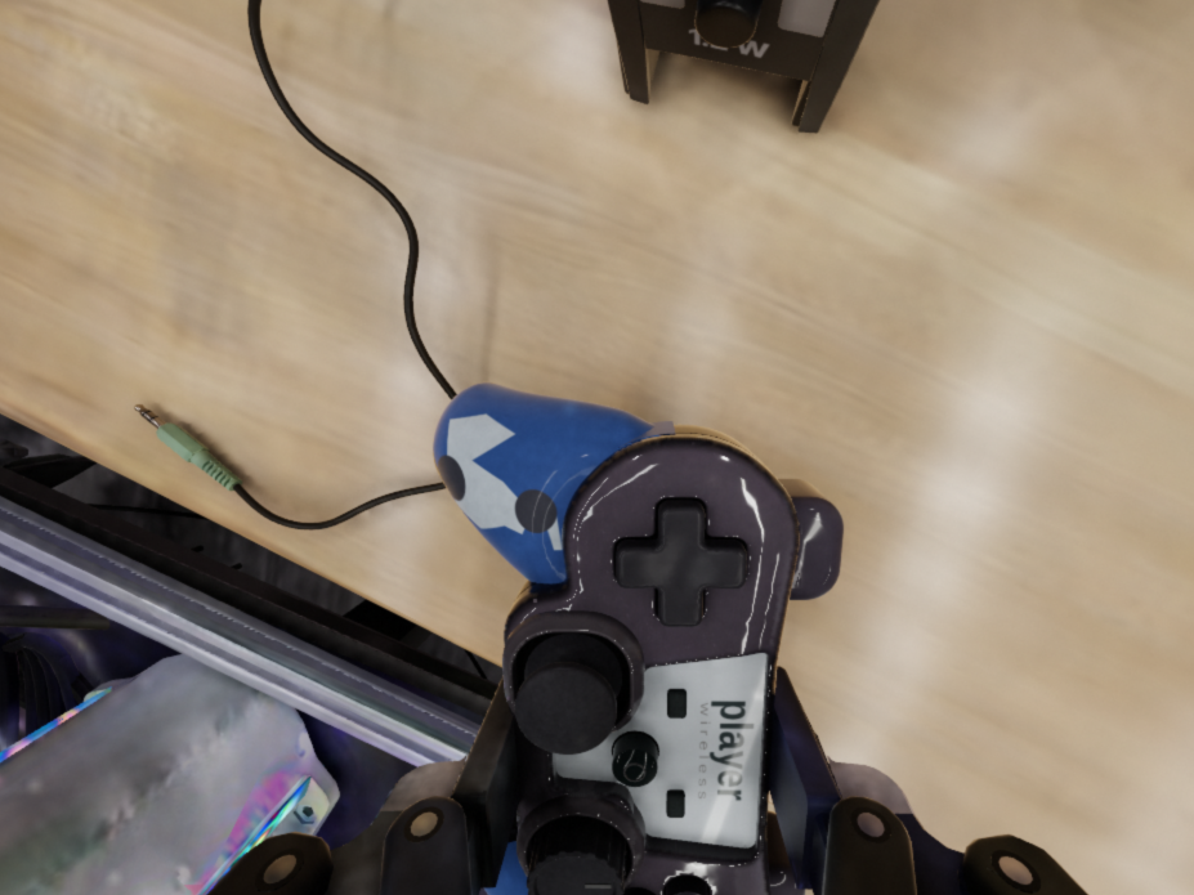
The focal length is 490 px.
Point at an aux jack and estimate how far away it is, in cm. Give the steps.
Location: (208, 462)
Endpoints: (135, 404), (234, 485)
Apparent size = √((234 − 135)² + (485 − 404)²) = 128 px
Actual size ≈ 5.1 cm
Depth = focal length × actual size / apparent size = 490 × 5.1 / 128 = 19.5 cm
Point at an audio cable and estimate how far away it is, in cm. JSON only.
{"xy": [254, 0], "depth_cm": 13.9}
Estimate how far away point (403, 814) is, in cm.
7.9
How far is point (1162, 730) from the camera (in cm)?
18.2
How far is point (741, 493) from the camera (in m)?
0.091
